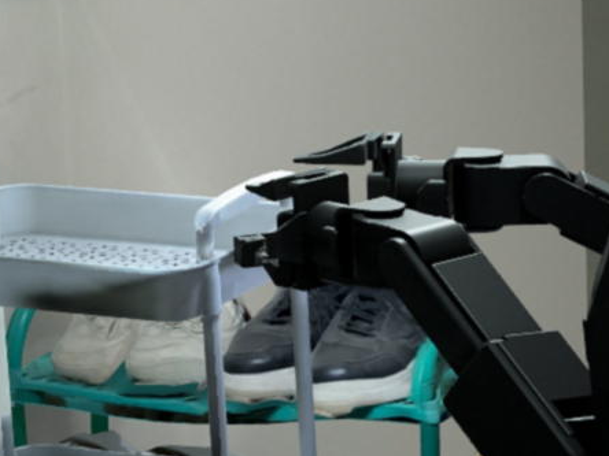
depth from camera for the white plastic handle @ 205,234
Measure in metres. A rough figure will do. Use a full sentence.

Along the camera's viewing axis, the white plastic handle @ 205,234 is 3.3 m out.

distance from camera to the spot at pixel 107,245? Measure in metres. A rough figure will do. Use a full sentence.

The scene depth at the spot at pixel 107,245 is 3.6 m.

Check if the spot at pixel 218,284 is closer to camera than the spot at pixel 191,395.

yep

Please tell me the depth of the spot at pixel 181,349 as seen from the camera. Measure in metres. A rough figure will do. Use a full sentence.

The depth of the spot at pixel 181,349 is 4.0 m.

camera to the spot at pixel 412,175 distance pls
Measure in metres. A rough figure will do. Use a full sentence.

The spot at pixel 412,175 sits 3.4 m from the camera.

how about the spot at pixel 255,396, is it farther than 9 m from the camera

nope

